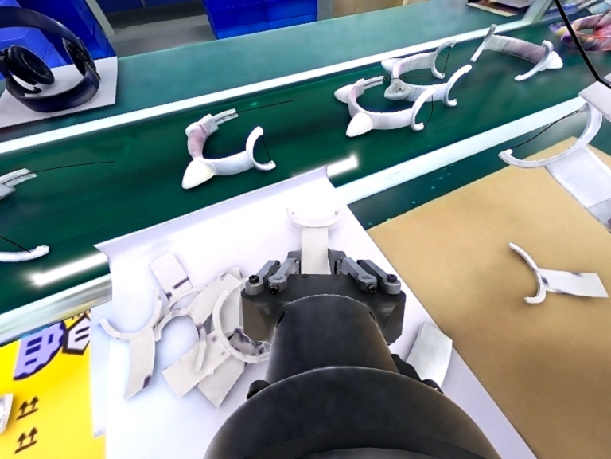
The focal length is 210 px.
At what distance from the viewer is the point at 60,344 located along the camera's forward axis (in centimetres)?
22.1

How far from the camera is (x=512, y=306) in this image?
0.757 ft

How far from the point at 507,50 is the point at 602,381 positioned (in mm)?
779

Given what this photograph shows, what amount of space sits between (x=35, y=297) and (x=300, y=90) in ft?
1.87

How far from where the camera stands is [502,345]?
0.21m

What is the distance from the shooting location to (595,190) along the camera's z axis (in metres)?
0.19

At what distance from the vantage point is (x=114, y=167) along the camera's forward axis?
1.226 feet

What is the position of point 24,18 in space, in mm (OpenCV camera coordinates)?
(-518, -388, 393)

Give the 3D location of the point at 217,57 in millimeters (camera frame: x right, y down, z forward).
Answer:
(-243, -474, 590)

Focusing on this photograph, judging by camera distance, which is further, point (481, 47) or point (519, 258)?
point (481, 47)

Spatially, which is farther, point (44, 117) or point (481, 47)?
point (481, 47)

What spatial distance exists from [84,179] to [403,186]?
525mm

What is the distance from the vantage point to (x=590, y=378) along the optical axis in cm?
19.7

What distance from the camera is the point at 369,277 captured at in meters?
0.12

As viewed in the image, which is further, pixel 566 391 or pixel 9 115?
pixel 9 115

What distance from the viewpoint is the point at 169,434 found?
0.18 m

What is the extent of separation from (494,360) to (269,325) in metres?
0.24
